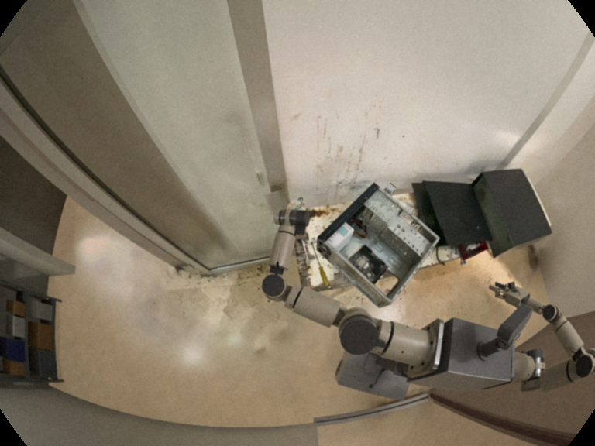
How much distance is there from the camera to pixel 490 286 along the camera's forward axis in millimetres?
770

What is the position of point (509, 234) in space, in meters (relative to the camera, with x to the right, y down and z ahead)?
(1.122, 0.059, 0.933)

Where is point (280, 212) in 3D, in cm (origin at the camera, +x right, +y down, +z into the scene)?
(-5.9, -3.7, 85.2)

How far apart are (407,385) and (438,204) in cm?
120.1

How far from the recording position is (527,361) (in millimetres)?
495

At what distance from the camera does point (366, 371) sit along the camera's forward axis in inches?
52.15

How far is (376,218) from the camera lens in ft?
3.920

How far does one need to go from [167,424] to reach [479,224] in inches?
106.06

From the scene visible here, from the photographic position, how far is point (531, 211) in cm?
97.6

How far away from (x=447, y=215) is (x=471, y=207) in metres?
0.215

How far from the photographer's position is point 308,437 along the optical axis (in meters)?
1.149

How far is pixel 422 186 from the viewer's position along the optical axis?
49.54 inches

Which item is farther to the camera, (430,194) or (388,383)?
(388,383)

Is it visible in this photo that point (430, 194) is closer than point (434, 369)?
No

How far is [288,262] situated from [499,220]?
116.8 centimetres

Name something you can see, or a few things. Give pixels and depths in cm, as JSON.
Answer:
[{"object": "grey metal computer case", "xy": [412, 242], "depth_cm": 100.3}, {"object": "black computer case side panel", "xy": [450, 196], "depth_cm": 115.5}]

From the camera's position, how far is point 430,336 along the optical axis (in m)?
0.610

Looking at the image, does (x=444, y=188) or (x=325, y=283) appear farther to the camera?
(x=444, y=188)
